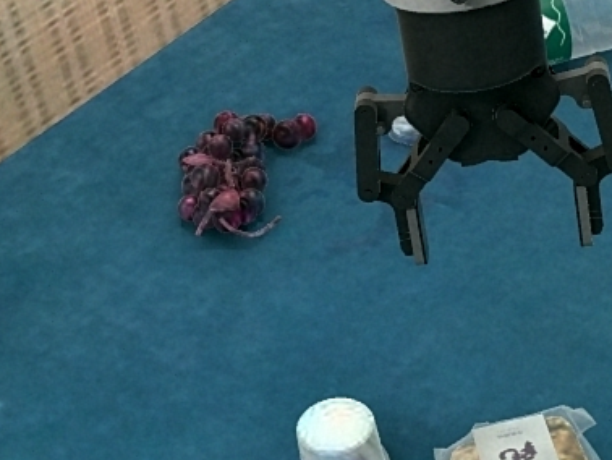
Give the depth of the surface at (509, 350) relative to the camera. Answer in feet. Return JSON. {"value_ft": 4.1}
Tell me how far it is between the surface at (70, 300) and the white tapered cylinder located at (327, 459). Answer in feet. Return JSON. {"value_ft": 1.0}
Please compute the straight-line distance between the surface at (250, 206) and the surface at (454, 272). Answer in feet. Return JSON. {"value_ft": 0.5}
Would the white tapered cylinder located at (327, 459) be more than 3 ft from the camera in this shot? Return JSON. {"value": true}
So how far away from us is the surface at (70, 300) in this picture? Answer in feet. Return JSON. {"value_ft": 4.4}
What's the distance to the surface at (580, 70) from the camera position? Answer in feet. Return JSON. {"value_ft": 3.4}
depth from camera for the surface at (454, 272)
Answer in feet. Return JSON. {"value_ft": 4.3}
